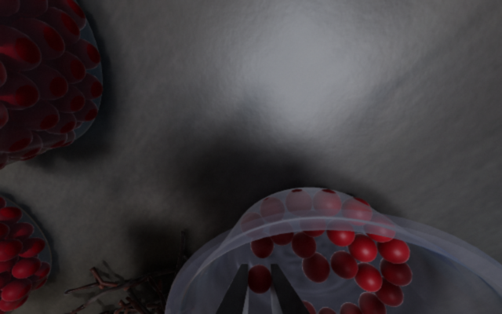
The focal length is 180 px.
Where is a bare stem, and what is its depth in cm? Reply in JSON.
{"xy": [97, 279], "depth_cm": 13.6}
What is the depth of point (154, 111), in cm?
9.8
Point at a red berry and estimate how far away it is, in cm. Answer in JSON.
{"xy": [314, 271], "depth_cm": 9.2}
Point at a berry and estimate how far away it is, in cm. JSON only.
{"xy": [260, 275], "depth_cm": 9.1}
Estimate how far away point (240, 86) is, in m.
0.09
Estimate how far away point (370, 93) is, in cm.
8.1
